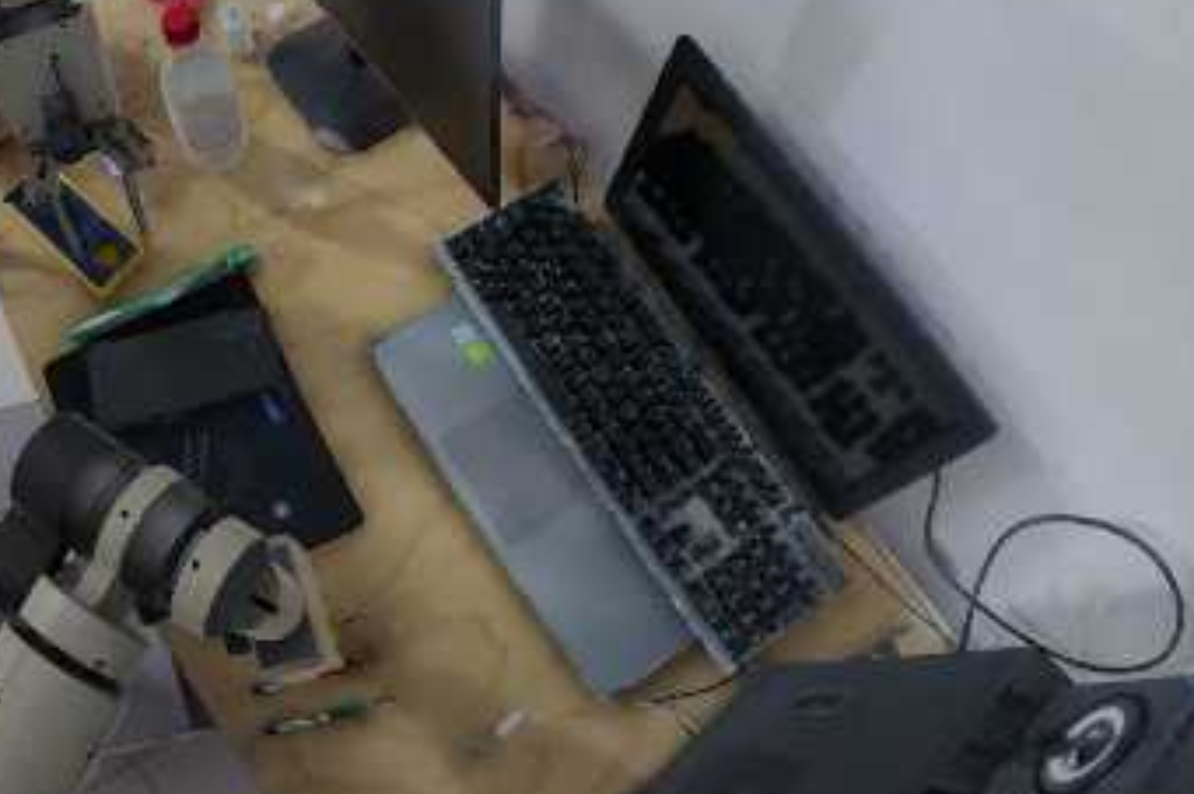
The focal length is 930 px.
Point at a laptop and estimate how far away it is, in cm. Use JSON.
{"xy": [870, 435], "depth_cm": 68.6}
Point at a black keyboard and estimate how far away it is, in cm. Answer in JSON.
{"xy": [719, 487], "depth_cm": 75.5}
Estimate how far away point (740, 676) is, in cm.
72.6
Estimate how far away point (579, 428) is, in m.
0.750
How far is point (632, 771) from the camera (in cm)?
67.9
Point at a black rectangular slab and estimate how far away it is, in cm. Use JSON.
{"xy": [187, 365], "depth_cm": 74.2}
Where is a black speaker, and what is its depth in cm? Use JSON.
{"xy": [1143, 750], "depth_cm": 28.0}
